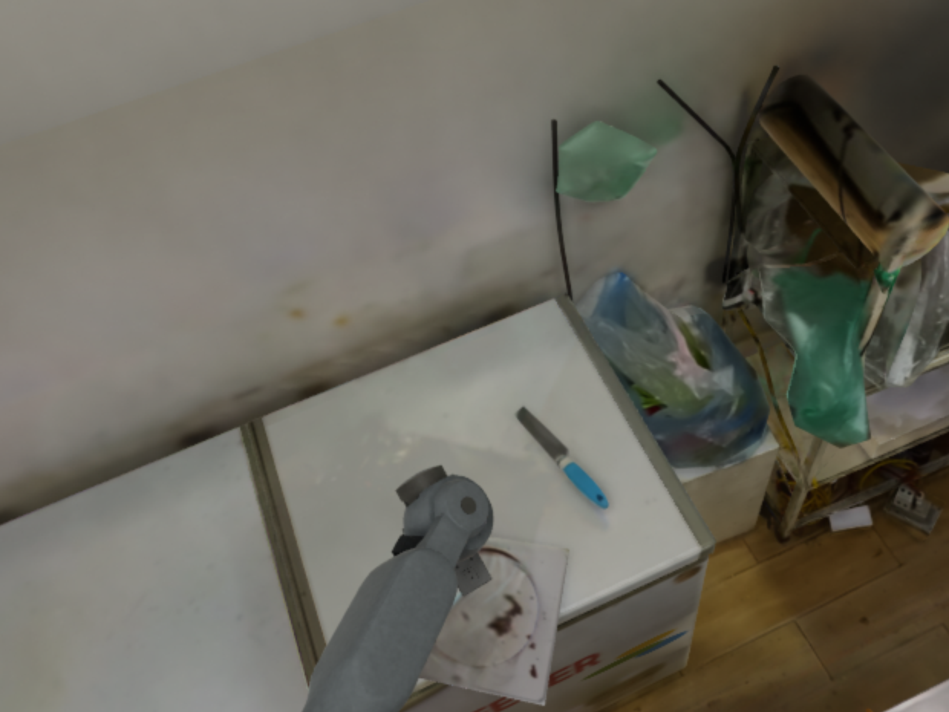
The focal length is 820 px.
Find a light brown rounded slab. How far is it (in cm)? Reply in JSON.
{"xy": [897, 218], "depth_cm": 109.7}
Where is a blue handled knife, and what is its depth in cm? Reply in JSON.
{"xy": [574, 475], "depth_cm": 126.8}
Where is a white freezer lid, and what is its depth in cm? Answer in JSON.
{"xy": [339, 541], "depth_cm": 126.3}
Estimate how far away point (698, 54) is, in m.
1.242
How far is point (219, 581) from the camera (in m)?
1.247
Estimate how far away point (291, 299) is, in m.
1.303
